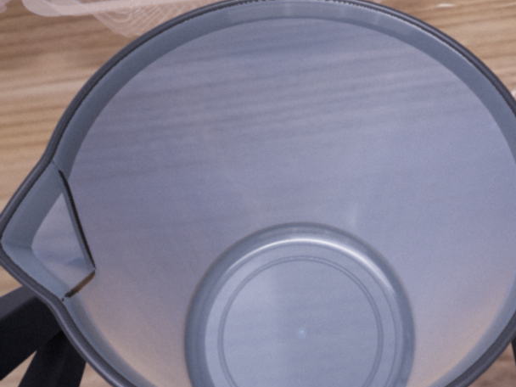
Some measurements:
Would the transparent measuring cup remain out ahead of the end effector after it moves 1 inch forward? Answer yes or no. yes
